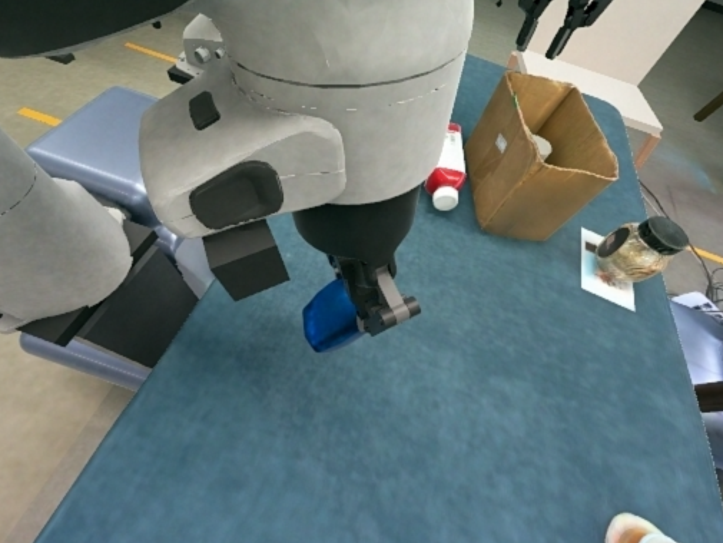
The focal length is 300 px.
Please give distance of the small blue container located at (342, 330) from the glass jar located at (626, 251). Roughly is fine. Just about 0.49 metres.
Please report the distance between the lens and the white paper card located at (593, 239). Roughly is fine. About 0.56 metres.
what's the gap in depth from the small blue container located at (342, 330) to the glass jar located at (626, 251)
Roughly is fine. Looks like 0.21 metres.
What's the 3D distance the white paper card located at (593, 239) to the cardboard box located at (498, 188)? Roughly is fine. Straight line: 0.24 metres.
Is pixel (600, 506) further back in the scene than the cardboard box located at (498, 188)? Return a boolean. False
